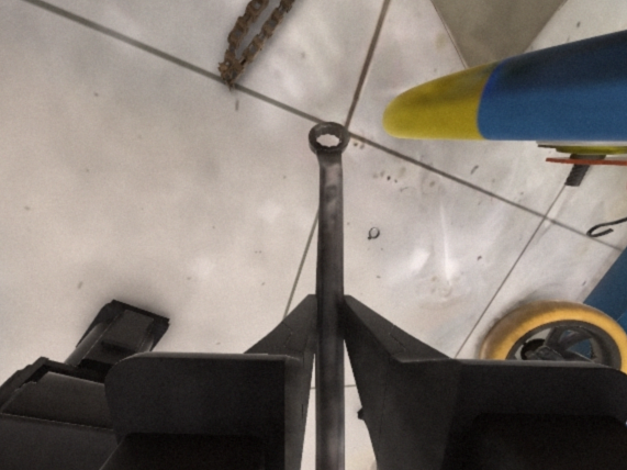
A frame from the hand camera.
Question: Is the point at (x=279, y=124) nearer to the camera than the metal wrench near (x=325, y=384), or the other way round?
Answer: the metal wrench near (x=325, y=384)

Question: Estimate depth: the point at (x=170, y=92). Roughly is fine.
Answer: 18 cm

Question: What's the distance from my viewpoint to the point at (x=237, y=418)? Roughly is fine.
Answer: 3 cm

Question: How far does the point at (x=103, y=407) lie from the point of view of this shot? Roughly is fine.
Answer: 14 cm

